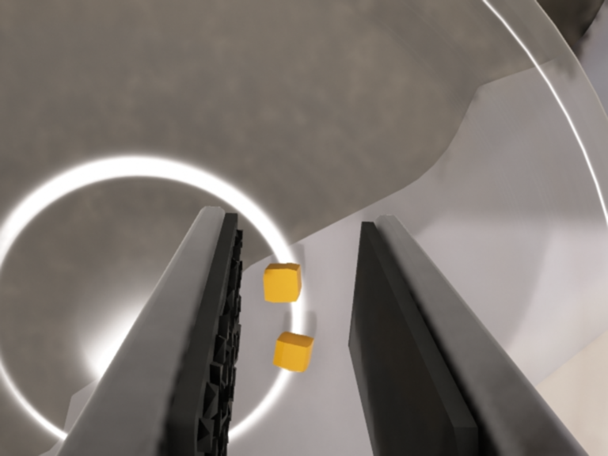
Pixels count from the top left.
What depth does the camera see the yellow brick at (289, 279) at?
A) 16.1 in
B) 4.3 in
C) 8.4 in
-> B
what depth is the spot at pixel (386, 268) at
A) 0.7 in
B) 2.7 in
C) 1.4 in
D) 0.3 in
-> B
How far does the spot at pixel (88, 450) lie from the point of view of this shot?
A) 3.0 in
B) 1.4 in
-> B
